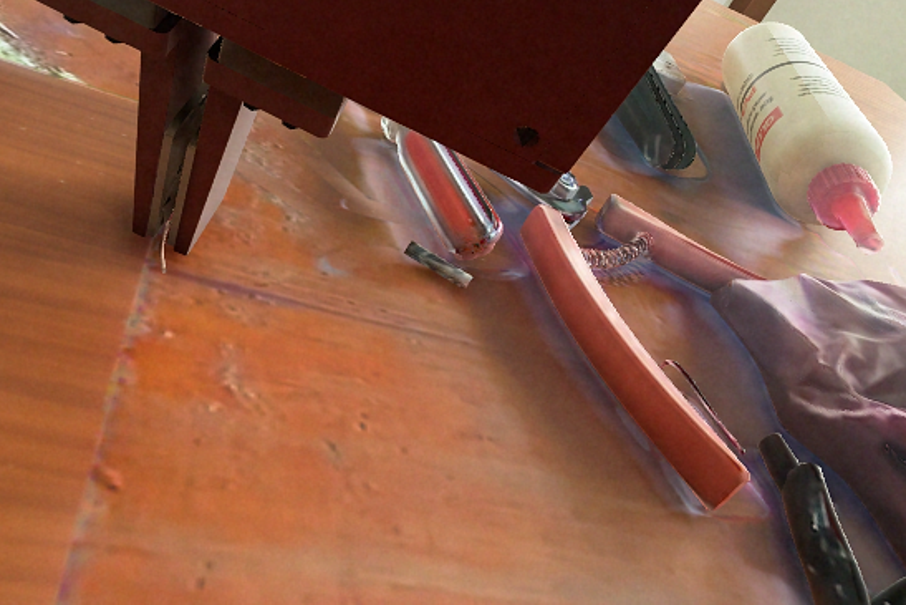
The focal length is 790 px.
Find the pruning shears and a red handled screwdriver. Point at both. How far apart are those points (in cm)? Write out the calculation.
Pruning shears: at (552, 209), depth ≈ 27.4 cm
Red handled screwdriver: at (438, 171), depth ≈ 25.4 cm
Gap in the image plane ≈ 4.1 cm
Depth gap = 27.4 − 25.4 = 2.0 cm
Distance = √(gap in the image plane² + depth gap²) = √(4.1² + 2.0²) = 4.6 cm
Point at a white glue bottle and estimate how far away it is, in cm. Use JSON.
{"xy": [810, 133], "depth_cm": 39.6}
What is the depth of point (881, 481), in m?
0.246
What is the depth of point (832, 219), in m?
0.386
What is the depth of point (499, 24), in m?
0.121
